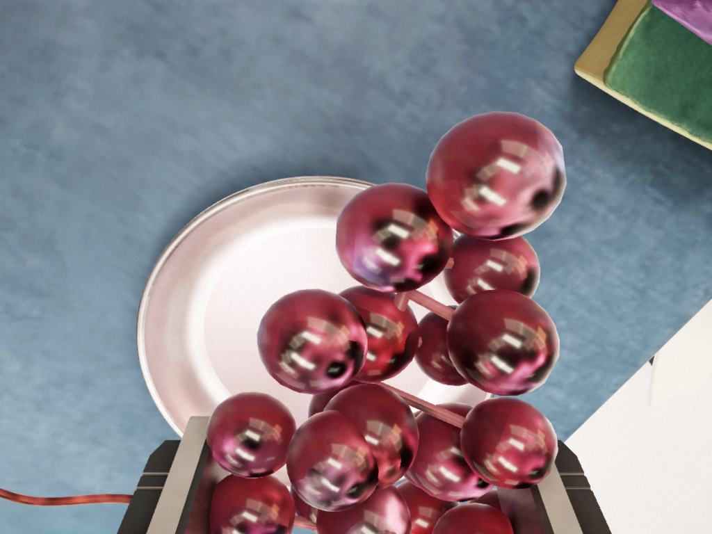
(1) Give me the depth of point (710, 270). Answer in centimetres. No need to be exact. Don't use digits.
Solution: Twenty-six centimetres
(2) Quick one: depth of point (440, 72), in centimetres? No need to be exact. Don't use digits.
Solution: Twenty-three centimetres
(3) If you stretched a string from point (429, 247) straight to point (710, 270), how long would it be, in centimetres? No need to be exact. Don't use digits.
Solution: Nineteen centimetres
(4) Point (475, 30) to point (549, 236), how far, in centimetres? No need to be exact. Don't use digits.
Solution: Eight centimetres
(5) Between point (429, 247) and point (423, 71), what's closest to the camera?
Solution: Point (429, 247)
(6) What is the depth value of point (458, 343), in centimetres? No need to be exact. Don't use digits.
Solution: Twelve centimetres
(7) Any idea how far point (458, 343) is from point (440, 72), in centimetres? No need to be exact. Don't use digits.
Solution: Fourteen centimetres
